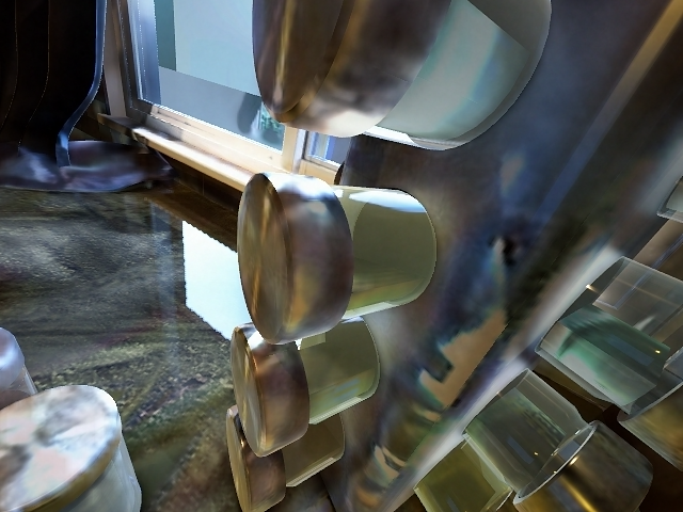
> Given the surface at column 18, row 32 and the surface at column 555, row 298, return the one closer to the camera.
Of the surface at column 18, row 32 and the surface at column 555, row 298, nearest the camera position is the surface at column 555, row 298.
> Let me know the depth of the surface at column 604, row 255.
From the lens, the surface at column 604, row 255 is about 2.6 inches away.
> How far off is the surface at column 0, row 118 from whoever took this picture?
The depth at the surface at column 0, row 118 is 18.5 inches.
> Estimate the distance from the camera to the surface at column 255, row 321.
From where the picture was taken, the surface at column 255, row 321 is about 3.0 inches away.
